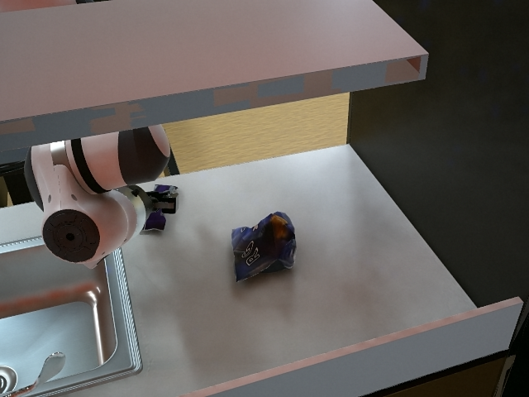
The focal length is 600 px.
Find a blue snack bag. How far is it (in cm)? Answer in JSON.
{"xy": [264, 256], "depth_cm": 101.0}
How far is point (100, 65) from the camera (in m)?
0.505
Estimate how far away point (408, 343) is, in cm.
80.2
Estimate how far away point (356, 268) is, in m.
1.038
